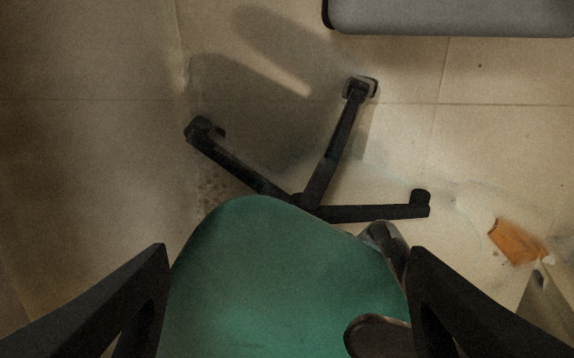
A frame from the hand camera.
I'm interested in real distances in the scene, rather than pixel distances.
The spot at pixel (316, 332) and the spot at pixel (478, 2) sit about 615 millimetres from each other.
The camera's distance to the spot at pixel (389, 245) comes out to 611 millimetres.
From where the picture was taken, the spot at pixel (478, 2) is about 683 millimetres away.
